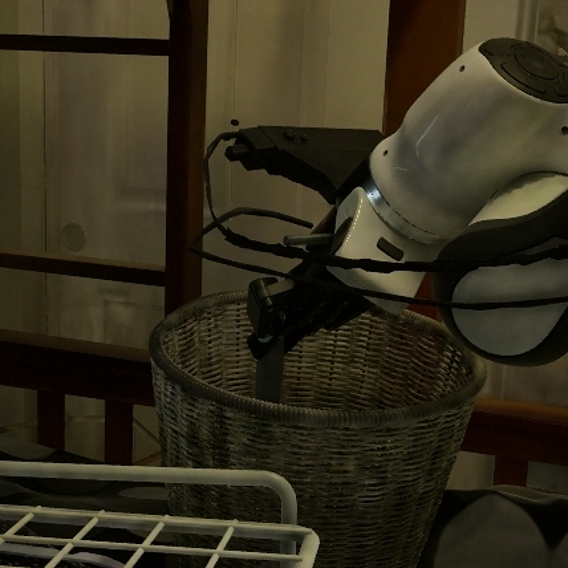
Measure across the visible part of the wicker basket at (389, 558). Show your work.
True size ≈ 25.1 cm
Opposite edges: (155, 400), (439, 505)
Size in the image = √((439 − 155)² + (505 − 400)²) = 303 px
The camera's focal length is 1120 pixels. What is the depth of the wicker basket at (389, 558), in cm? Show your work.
Distance = focal length × true size / size in the image = 1120 × 25.1 / 303 = 92.8 cm
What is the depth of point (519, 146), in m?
0.73
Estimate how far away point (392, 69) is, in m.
1.22
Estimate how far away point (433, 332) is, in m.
1.03
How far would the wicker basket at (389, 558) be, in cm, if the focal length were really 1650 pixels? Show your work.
Distance = focal length × true size / size in the image = 1650 × 25.1 / 303 = 136.7 cm
